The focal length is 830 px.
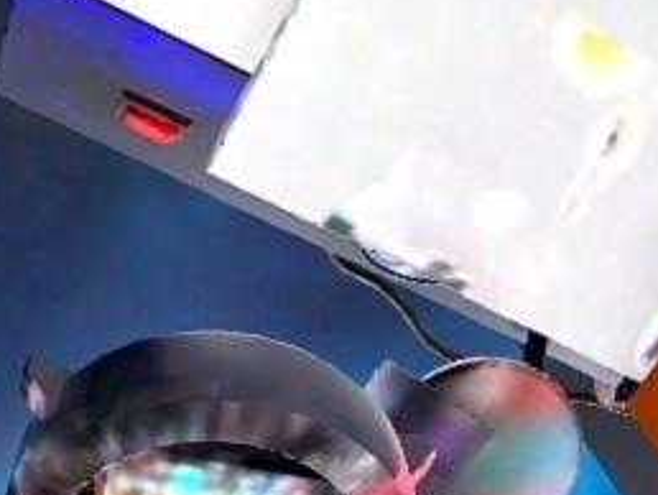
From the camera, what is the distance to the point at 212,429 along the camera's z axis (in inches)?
3.18

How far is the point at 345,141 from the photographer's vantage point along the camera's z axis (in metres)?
0.19

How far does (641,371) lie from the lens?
23.7cm

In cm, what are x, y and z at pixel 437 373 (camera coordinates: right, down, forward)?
(1.6, 1.8, 11.7)

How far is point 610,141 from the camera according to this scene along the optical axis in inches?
8.10

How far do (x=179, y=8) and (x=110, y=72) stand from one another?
39 mm

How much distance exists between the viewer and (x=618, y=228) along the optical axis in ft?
0.71

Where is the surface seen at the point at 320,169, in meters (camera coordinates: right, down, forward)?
(-0.002, -0.018, 0.196)

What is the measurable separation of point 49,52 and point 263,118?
92 mm

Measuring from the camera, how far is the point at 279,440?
82 millimetres

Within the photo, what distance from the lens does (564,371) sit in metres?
0.69

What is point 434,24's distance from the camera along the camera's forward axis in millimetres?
187

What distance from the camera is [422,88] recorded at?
0.19 meters

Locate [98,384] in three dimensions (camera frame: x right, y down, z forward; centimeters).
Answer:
(-2.4, 1.4, 8.3)
